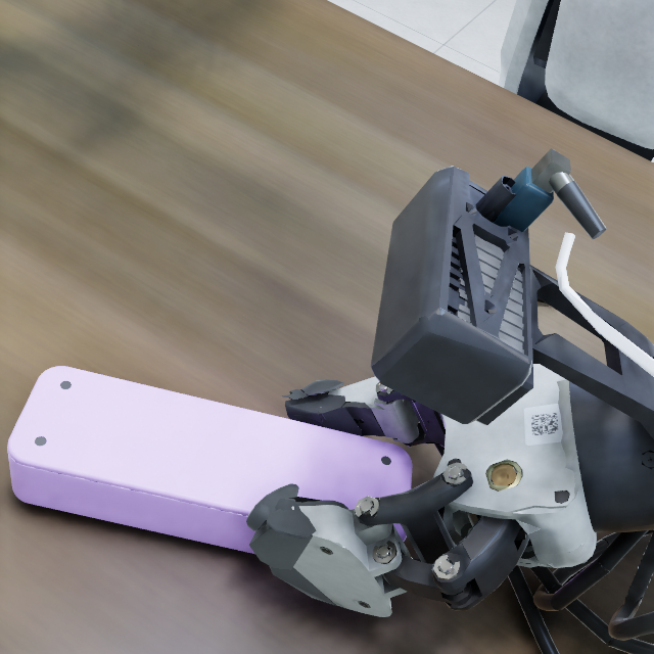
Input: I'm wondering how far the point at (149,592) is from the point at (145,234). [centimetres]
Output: 20.8
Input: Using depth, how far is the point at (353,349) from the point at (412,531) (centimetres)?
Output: 16.2
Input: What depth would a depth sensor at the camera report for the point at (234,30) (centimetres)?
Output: 62.1
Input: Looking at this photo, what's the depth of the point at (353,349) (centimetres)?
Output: 42.9
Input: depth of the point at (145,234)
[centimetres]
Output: 45.2
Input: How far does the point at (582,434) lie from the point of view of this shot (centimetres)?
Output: 26.7
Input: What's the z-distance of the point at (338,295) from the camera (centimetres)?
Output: 45.4
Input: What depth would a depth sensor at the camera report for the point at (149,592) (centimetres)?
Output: 31.9
